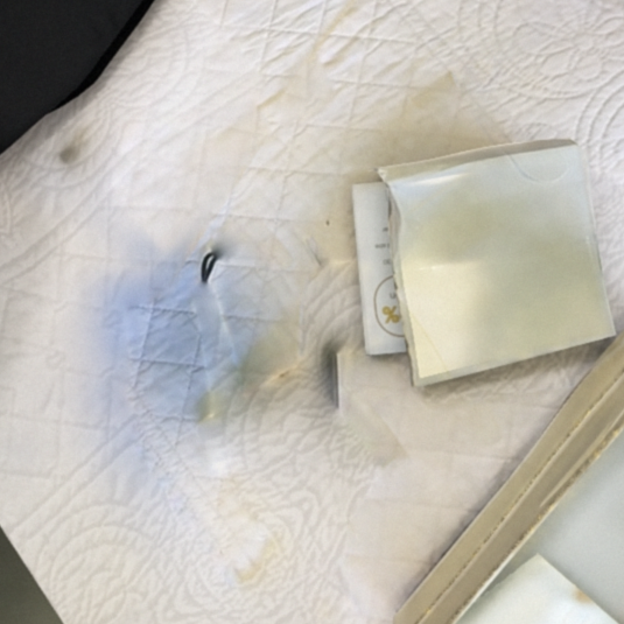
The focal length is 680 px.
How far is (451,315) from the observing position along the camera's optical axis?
1.177ft

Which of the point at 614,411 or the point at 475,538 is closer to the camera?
the point at 614,411

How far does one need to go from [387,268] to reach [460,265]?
0.04 meters

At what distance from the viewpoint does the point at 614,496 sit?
0.32m

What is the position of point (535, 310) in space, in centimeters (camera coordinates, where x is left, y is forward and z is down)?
(-11.5, 34.8, -0.1)

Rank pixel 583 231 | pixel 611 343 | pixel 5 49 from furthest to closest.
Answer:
pixel 5 49 > pixel 611 343 > pixel 583 231

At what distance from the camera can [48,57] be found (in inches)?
15.91

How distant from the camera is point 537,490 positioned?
278 mm

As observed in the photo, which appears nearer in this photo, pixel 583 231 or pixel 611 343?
pixel 583 231

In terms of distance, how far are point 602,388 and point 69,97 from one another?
34.3 centimetres

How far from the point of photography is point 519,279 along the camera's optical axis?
35.2 cm

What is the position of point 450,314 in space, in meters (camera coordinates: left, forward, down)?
(-0.074, 0.359, 0.001)

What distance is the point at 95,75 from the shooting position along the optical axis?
1.356 ft

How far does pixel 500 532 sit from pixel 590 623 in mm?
49

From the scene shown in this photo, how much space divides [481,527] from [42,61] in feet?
1.18

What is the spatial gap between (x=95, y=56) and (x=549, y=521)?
1.182 ft

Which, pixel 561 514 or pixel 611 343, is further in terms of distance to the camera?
pixel 611 343

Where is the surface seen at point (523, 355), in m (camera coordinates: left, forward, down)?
(-0.108, 0.346, 0.022)

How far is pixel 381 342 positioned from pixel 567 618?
0.16 metres

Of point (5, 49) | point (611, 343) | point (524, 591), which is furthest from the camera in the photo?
point (5, 49)

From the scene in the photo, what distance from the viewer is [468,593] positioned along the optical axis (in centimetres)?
24.6

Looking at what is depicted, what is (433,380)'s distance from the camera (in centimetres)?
35.6

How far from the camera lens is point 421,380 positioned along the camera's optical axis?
1.173ft
